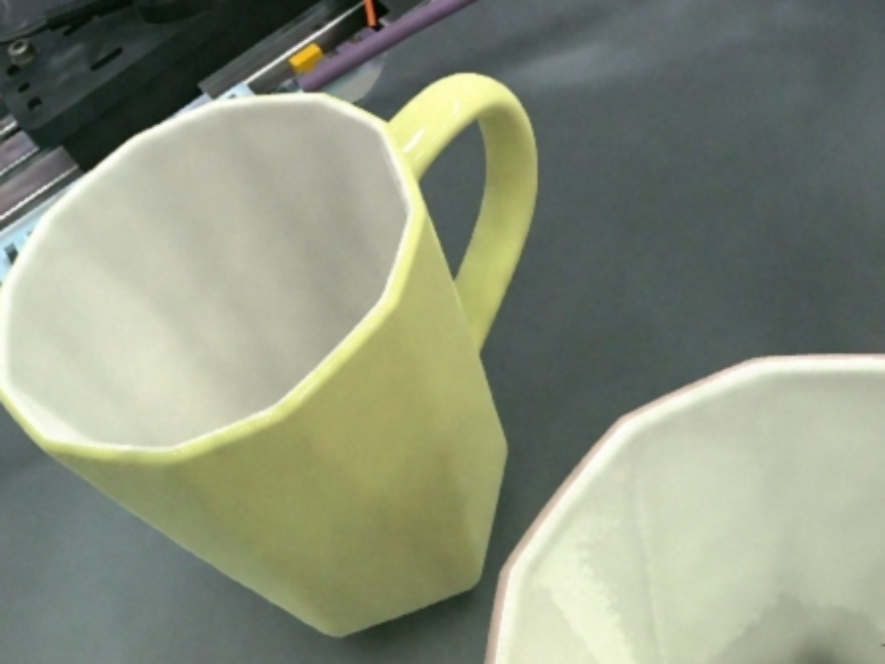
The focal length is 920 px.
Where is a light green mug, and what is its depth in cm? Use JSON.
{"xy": [362, 421], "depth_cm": 15.2}
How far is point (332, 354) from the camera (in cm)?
14.1
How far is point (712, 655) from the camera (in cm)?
17.6
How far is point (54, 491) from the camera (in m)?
0.29
